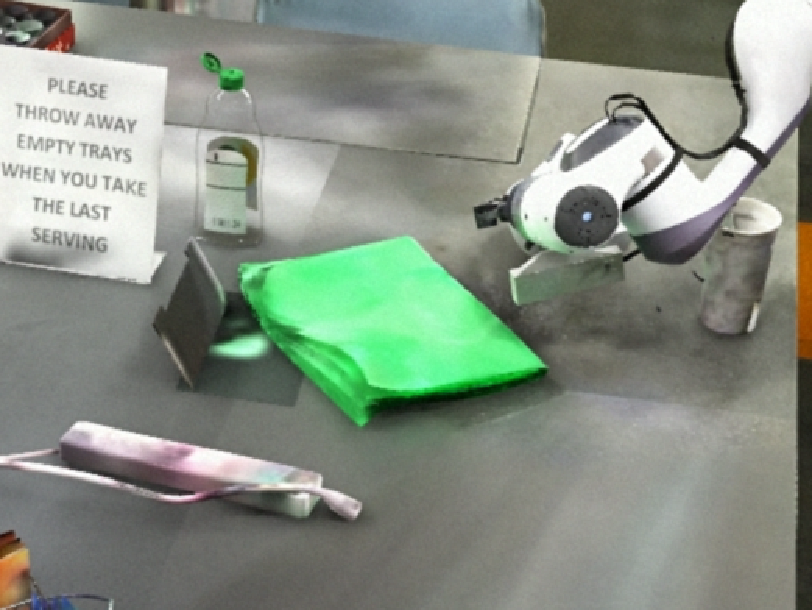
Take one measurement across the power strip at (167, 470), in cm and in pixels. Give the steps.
Actual span ≈ 32.5 cm
Edge pixels: (57, 447), (358, 512)
Span in the image = √((358 − 57)² + (512 − 447)²) = 308 px
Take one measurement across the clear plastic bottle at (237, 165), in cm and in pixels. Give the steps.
Actual span ≈ 8.2 cm
Edge pixels: (196, 165), (263, 166)
Span in the image = √((263 − 196)² + (166 − 165)²) = 67 px
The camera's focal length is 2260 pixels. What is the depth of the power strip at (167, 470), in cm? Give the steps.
Distance = focal length × actual span / span in the image = 2260 × 32.5 / 308 = 238.5 cm
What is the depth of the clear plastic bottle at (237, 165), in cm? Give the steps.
Distance = focal length × actual span / span in the image = 2260 × 8.2 / 67 = 276.6 cm
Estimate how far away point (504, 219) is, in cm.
267.2
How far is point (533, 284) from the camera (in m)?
2.615
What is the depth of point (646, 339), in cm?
266.6
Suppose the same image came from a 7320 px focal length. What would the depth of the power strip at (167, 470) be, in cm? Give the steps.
Distance = focal length × actual span / span in the image = 7320 × 32.5 / 308 = 772.4 cm
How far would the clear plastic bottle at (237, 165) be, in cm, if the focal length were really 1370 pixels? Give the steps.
Distance = focal length × actual span / span in the image = 1370 × 8.2 / 67 = 167.7 cm
